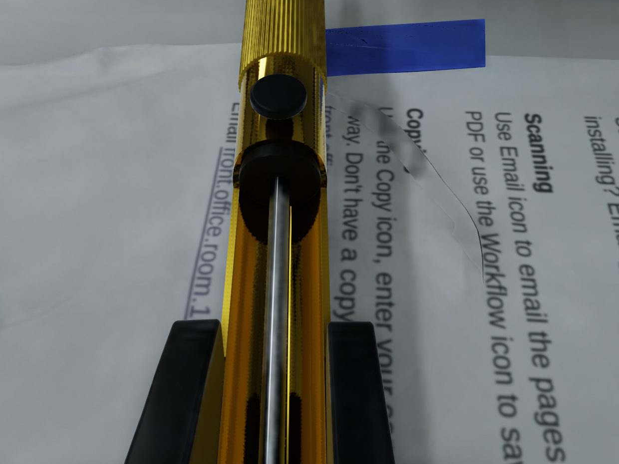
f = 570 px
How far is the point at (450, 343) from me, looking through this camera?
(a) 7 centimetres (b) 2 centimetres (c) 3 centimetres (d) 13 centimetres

d

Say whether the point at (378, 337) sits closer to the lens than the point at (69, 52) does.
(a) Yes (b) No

a

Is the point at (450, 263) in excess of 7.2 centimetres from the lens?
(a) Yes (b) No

a

